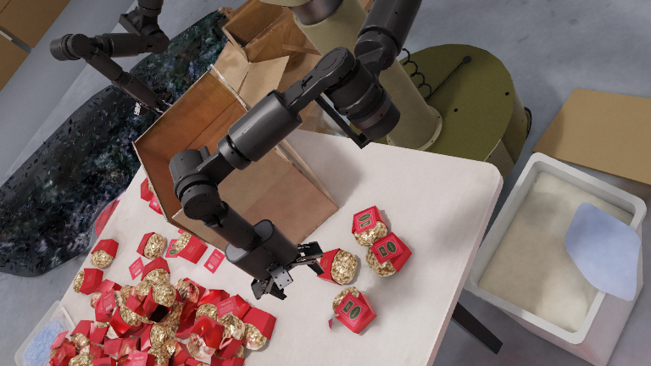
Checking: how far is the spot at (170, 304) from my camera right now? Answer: 1.30 m.
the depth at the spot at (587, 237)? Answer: 1.24 m.
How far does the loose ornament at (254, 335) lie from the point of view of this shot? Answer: 1.25 m.
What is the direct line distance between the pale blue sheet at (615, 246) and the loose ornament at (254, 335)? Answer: 0.81 m.
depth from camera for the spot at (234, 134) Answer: 0.80 m.
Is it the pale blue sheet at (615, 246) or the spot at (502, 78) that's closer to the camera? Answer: The pale blue sheet at (615, 246).
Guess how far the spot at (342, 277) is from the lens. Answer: 1.20 m.
